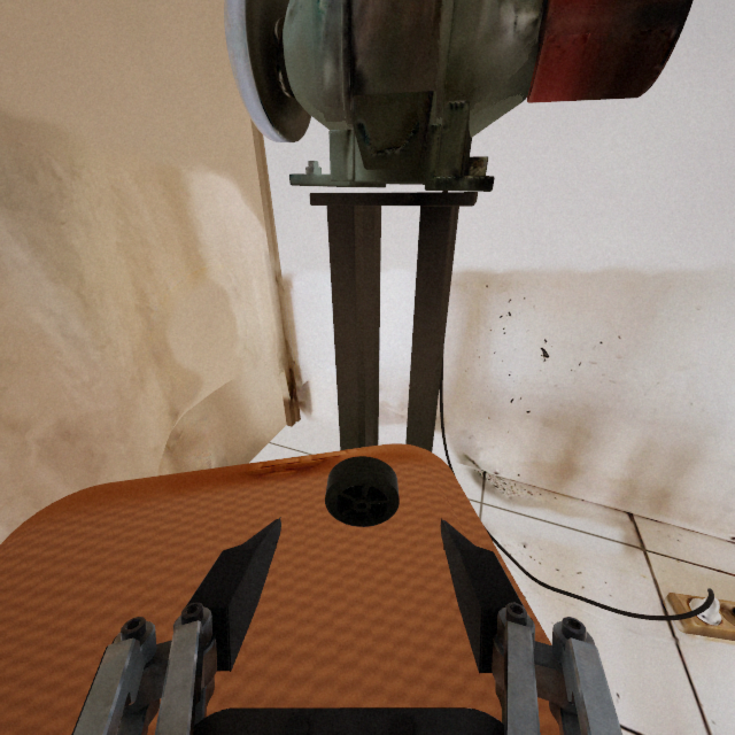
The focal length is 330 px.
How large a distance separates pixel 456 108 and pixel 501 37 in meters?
0.06

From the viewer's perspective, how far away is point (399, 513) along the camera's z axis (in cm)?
20.0

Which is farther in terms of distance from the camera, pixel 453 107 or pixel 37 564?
pixel 453 107

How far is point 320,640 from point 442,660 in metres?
0.05

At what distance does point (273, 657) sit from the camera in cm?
13.9

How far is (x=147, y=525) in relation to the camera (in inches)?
7.64

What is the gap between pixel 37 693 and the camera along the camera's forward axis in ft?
0.42

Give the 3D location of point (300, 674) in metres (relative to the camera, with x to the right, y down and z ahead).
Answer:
(-0.027, 0.123, 0.134)

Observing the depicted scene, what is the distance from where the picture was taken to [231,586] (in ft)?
0.34

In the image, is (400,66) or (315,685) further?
(400,66)

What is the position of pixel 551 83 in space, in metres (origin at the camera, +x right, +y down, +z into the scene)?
(0.149, -0.229, 0.268)

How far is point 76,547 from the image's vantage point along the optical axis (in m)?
0.18

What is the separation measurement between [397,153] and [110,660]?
32.2 centimetres

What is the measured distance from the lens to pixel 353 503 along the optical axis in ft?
0.59

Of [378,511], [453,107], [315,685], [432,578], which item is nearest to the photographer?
[315,685]

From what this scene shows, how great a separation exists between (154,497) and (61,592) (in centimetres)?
5.8

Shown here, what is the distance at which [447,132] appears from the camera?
0.26 meters
